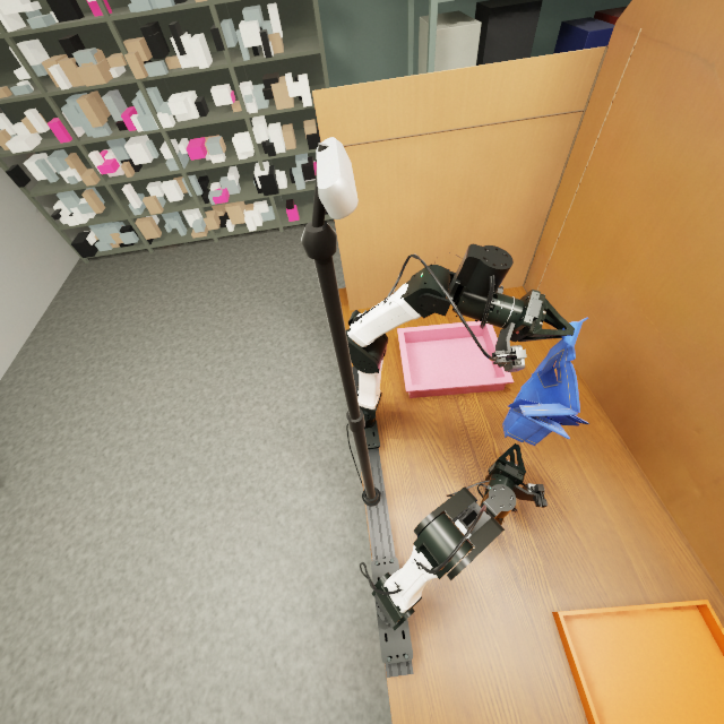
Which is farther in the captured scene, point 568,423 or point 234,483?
point 234,483

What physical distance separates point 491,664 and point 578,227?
1.21 meters

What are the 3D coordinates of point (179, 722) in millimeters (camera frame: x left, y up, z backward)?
(692, -1365, -1295)

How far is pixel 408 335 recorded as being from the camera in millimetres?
1308

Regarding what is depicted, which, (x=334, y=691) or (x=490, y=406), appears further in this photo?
(x=334, y=691)

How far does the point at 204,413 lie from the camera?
2.14 metres

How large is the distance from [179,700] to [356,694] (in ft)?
2.28

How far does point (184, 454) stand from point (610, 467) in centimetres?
201.6

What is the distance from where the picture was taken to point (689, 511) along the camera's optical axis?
847 mm

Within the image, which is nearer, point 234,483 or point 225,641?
point 225,641

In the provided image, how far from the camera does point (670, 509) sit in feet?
2.96

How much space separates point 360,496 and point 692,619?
123.1 cm

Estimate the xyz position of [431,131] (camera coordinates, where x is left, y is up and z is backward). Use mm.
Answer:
(-200, 661, -982)

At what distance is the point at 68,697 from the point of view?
1370mm

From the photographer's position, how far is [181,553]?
1655 millimetres

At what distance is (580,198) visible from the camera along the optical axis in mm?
1050

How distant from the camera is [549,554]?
875 millimetres
